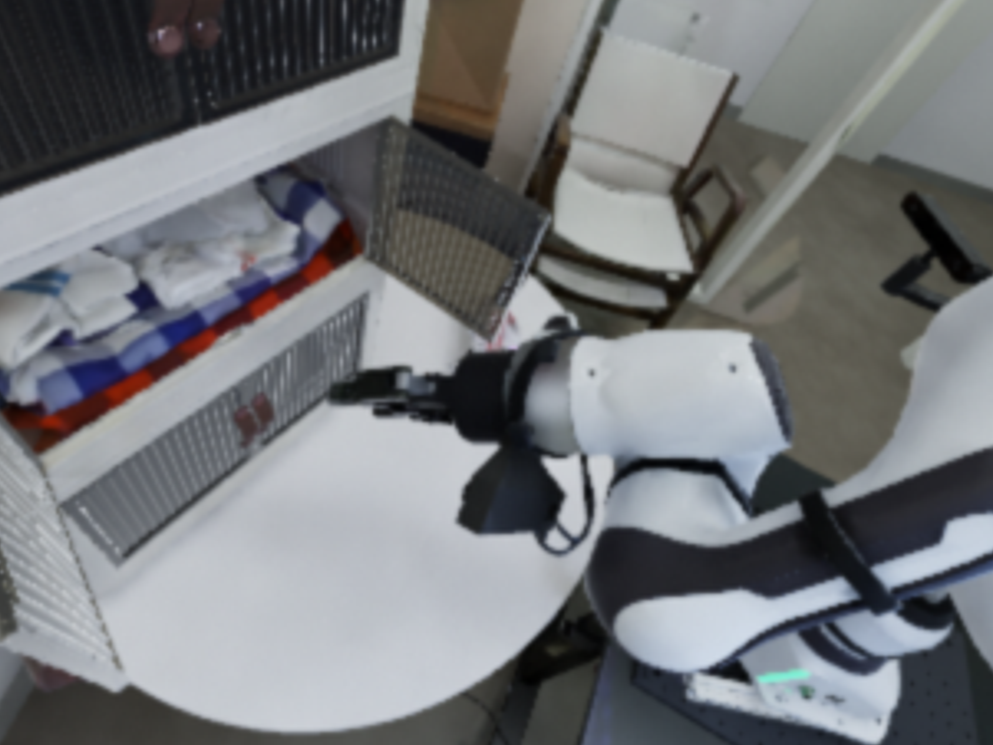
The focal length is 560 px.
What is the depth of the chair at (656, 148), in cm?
166.0
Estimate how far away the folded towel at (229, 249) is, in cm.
63.3
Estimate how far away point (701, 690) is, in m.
0.681
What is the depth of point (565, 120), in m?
1.603
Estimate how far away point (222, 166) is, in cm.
42.1
